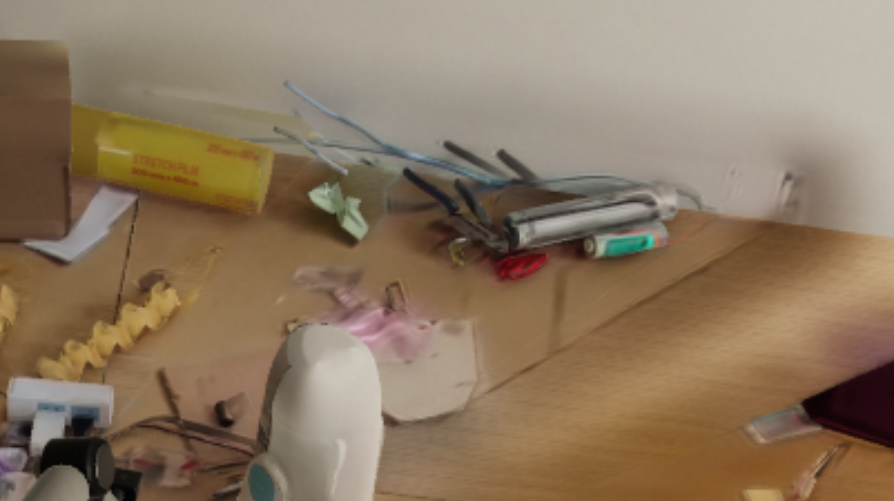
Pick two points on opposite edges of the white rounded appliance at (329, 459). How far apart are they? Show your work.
Physical size ≈ 14.8 cm
Opposite edges: (254, 449), (378, 466)
Size in the image = √((378 − 254)² + (466 − 449)²) = 125 px
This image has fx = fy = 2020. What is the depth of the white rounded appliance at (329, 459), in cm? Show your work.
Depth = focal length × physical size / size in the image = 2020 × 14.8 / 125 = 239.2 cm
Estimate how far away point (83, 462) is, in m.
2.056
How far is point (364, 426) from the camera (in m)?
2.324
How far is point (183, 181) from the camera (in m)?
2.848
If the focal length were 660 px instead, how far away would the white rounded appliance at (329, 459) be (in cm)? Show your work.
Depth = focal length × physical size / size in the image = 660 × 14.8 / 125 = 78.1 cm
